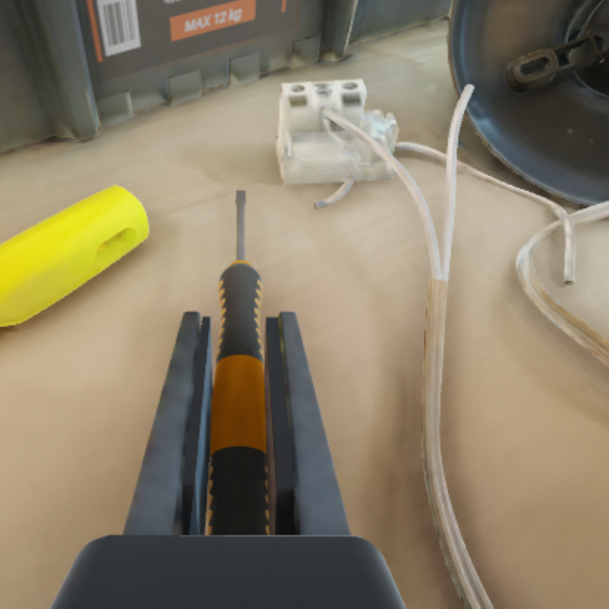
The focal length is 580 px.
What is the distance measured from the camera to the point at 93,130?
0.240 meters

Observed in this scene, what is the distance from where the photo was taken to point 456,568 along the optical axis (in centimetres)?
13.7

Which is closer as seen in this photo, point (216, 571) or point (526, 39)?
point (216, 571)

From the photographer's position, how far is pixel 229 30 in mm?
253

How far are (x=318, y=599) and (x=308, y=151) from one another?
0.200 meters

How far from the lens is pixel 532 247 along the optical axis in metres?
0.216

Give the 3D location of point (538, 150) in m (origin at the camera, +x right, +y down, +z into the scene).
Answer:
(0.095, -0.064, 0.245)

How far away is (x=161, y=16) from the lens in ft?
0.749

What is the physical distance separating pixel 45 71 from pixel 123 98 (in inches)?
1.51

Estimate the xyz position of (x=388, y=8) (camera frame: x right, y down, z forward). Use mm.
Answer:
(43, -156, 300)

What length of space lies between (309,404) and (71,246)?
105 millimetres

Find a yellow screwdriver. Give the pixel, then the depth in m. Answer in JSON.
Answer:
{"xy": [25, 257], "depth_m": 0.170}

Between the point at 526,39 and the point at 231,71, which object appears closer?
the point at 526,39

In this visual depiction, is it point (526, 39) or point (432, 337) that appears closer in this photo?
point (432, 337)

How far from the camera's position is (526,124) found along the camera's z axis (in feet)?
0.804

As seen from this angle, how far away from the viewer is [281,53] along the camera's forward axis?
280 mm

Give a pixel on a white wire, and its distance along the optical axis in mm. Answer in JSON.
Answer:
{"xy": [540, 200], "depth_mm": 235}

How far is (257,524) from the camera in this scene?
0.123 meters

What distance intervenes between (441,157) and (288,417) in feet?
0.556
